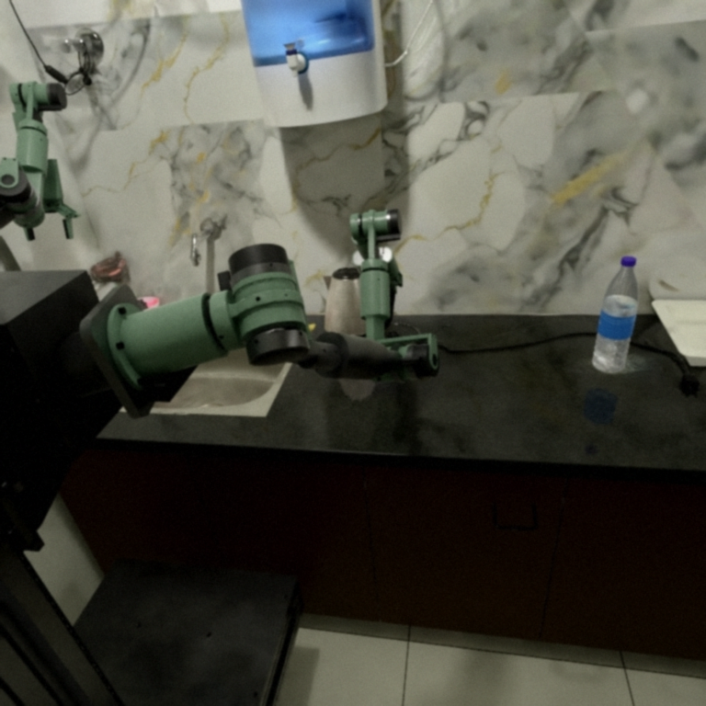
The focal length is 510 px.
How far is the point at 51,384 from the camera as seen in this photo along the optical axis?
686 millimetres

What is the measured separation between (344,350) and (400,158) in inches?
32.15

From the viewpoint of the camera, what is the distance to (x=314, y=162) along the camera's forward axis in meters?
1.45

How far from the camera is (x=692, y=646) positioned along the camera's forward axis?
132.3 centimetres

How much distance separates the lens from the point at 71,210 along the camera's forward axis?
51.50 inches

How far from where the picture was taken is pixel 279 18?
1062 mm

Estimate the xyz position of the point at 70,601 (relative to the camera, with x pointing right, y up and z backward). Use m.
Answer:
(-0.855, -0.752, -1.556)

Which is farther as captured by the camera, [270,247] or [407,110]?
[407,110]

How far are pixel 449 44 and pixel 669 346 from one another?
0.95 meters

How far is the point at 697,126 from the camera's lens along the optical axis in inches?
48.95

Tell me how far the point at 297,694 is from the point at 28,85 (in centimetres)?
169.8

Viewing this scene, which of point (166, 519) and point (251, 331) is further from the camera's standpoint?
point (166, 519)

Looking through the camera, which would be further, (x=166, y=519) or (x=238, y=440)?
(x=166, y=519)

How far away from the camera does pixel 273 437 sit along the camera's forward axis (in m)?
1.19

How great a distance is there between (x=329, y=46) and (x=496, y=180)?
563 mm

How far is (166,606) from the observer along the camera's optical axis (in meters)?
1.31

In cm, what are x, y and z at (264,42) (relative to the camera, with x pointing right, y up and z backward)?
(-19.1, 66.7, -110.7)
